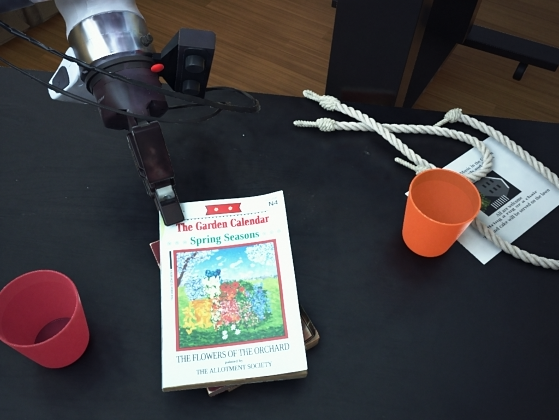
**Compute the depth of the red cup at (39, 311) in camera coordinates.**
approx. 21.6 inches

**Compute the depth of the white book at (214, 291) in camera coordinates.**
approx. 21.4 inches

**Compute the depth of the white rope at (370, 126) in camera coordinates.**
approx. 28.7 inches

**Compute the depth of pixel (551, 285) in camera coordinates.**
approx. 24.3 inches

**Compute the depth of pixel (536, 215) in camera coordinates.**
approx. 26.4 inches

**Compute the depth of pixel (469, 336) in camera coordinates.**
approx. 22.7 inches

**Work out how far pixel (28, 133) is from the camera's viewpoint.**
approx. 28.6 inches

